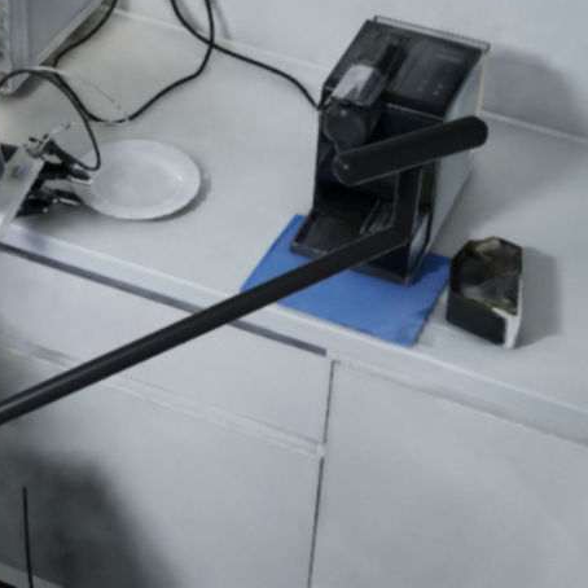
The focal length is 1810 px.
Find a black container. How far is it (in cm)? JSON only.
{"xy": [470, 293], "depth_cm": 243.3}
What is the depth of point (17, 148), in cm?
252.0
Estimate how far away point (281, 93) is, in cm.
285.2
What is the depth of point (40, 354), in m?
2.760
